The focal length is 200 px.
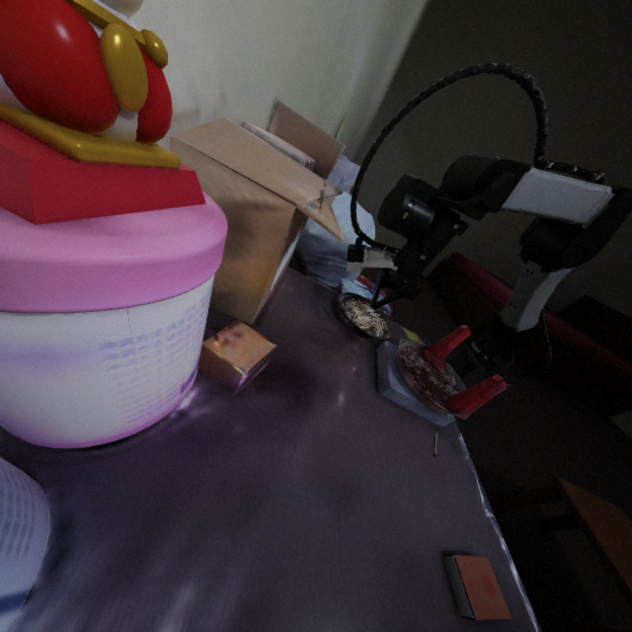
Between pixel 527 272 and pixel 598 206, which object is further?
pixel 527 272

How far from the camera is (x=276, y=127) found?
360 mm

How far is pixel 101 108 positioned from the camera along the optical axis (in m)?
0.06

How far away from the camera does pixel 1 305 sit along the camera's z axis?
63mm

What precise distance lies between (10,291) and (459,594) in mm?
361

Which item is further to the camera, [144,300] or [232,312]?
[232,312]

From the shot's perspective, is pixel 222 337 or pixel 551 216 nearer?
pixel 222 337

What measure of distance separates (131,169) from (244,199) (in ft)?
0.45

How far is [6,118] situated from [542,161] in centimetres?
48.7

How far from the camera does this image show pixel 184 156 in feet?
0.62

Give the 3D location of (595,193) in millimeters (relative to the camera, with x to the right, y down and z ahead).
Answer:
(414, -182, 296)

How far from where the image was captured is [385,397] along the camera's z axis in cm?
32.1

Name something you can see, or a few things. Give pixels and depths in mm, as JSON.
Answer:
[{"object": "low stool", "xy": [601, 517], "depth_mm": 593}, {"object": "orange brown matchbox", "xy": [471, 603], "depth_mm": 173}, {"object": "pink jar", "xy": [114, 381], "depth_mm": 112}]

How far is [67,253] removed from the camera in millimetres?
62

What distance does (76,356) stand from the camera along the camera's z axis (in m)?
0.09

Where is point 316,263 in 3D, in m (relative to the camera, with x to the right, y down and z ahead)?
(0.002, -0.215, 0.813)

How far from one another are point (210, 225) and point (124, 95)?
49 mm

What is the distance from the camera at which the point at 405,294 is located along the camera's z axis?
1.181ft
